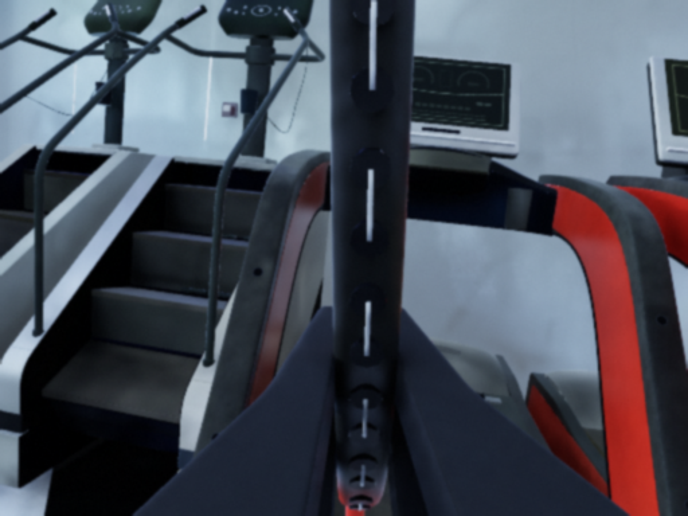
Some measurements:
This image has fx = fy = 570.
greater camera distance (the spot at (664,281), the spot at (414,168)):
The spot at (414,168).
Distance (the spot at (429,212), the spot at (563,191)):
46cm.
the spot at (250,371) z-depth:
113cm.
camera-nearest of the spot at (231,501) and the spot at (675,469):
The spot at (231,501).
